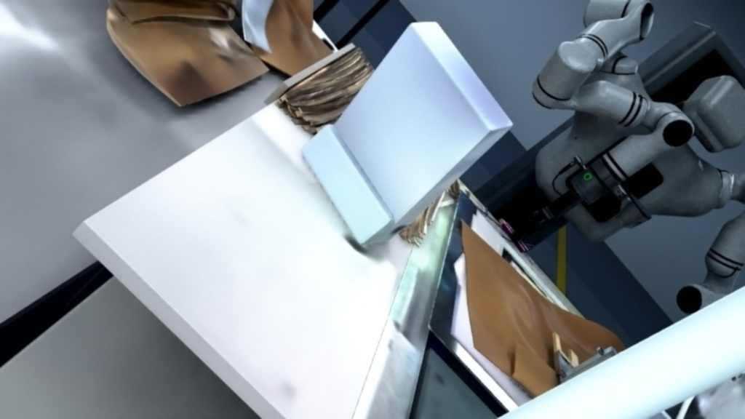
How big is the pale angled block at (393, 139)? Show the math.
Physical size ≈ 23.3 cm
Edges: (331, 199), (470, 66)
Size in pixels = √((470 − 331)² + (199 − 66)²) = 192 px
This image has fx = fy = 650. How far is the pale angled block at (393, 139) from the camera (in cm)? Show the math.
Depth = focal length × physical size / size in pixels = 650 × 23.3 / 192 = 78.9 cm
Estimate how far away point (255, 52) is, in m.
1.134
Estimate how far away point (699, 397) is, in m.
0.875
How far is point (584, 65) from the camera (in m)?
1.022
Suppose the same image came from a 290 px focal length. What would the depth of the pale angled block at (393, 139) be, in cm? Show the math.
Depth = focal length × physical size / size in pixels = 290 × 23.3 / 192 = 35.2 cm
